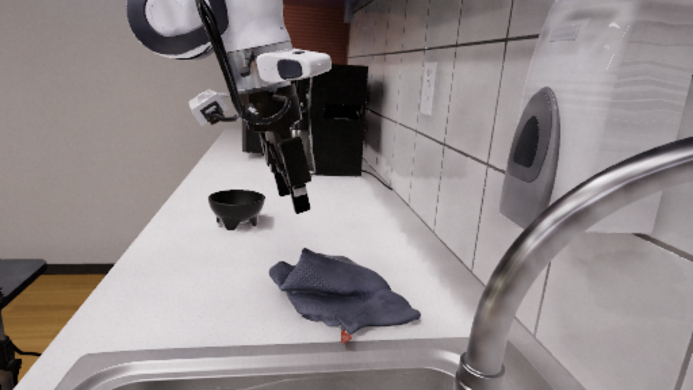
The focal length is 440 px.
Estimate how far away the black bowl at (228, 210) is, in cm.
90.6
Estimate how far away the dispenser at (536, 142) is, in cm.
43.1
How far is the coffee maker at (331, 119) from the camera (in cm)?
142.0
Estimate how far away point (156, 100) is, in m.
2.317
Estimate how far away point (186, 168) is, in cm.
243.7
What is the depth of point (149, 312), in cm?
61.7
